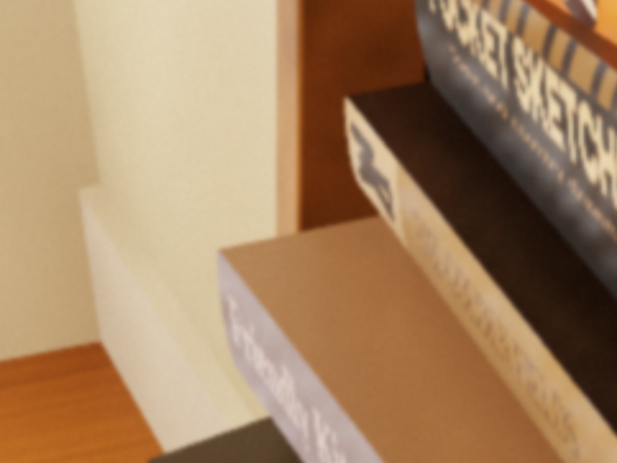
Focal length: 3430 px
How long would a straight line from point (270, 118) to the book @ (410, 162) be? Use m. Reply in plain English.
The Euclidean distance from point (270, 118) to the book @ (410, 162) measures 1.03 m.
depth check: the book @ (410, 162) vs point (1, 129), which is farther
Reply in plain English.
Between the book @ (410, 162) and point (1, 129), the object deeper in the scene is point (1, 129).
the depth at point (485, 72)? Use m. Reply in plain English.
In this image, the depth of point (485, 72) is roughly 0.48 m.
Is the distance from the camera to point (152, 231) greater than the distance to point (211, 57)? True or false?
true
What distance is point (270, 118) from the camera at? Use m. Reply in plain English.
The range from the camera to point (270, 118) is 1.52 m.
